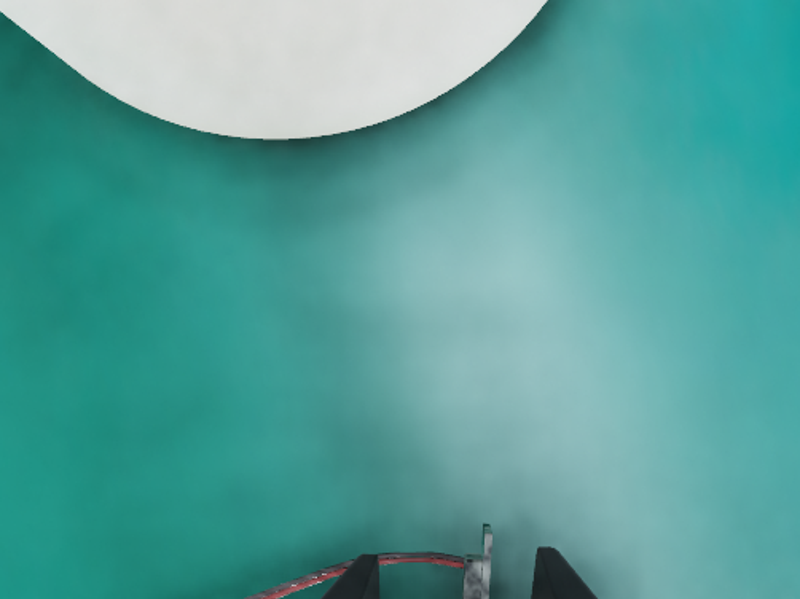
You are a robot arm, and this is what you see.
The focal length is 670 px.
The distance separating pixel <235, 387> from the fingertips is six centimetres.
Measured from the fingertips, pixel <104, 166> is eleven centimetres away.
